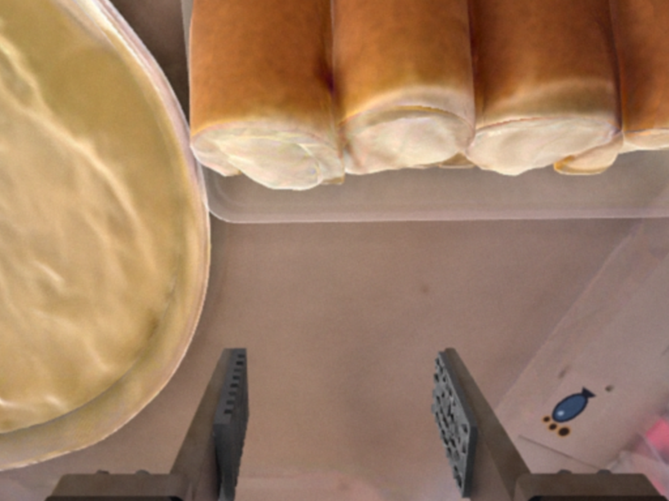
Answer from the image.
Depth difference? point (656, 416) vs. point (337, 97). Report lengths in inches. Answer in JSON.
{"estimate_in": 50.3}

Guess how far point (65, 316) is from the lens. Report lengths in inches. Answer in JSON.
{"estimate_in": 10.4}

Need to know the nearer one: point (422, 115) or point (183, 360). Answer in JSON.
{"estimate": "point (422, 115)"}

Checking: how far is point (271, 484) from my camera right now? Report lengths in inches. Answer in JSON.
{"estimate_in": 13.1}

